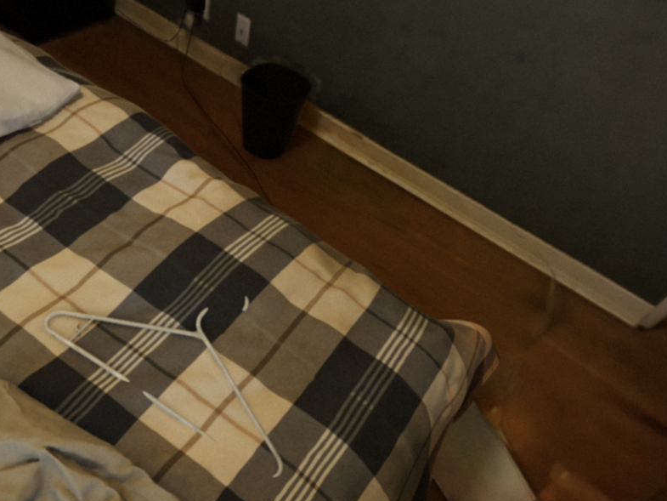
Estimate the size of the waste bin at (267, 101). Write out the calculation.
Actual size ≈ 33.6 cm
Edge pixels: (248, 151), (283, 65)
Size in the image = √((283 - 248)² + (151 - 65)²) = 93 px
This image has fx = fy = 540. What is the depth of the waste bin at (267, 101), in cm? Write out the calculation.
Depth = focal length · actual size / size in the image = 540 · 33.6 / 93 = 195.1 cm
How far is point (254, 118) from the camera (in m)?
1.97
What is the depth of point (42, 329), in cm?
81.7
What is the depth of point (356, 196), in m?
2.05
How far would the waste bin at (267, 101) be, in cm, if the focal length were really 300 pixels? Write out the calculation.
Depth = focal length · actual size / size in the image = 300 · 33.6 / 93 = 108.4 cm
